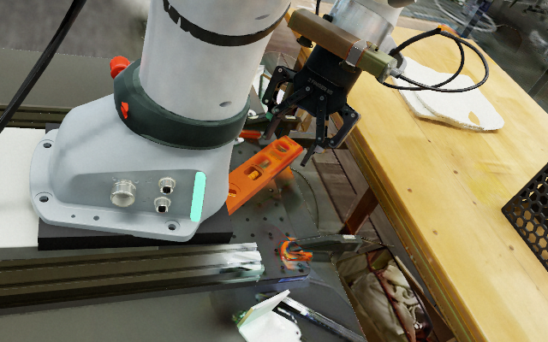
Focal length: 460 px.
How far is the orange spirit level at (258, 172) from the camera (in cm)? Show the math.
True size ≈ 4.4 cm
Edge pixels: (248, 159), (267, 183)
Size in pixels = √((267 - 248)² + (183 - 159)²) = 31 px
Distance from the camera = focal length × true size / size in pixels = 460 × 4.4 / 31 = 65.3 cm
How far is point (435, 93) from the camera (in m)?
0.954
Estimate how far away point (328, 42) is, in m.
0.551
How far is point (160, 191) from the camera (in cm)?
46.3
